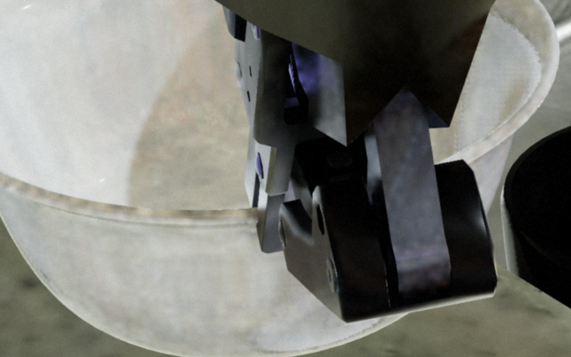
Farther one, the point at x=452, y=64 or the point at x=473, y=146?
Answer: the point at x=473, y=146
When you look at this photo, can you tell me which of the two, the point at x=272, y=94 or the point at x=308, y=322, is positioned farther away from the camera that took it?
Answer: the point at x=308, y=322
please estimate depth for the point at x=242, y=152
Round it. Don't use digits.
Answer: sixty-one centimetres
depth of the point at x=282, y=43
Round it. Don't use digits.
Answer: thirty-nine centimetres
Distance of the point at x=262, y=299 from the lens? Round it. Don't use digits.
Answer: fifty-one centimetres
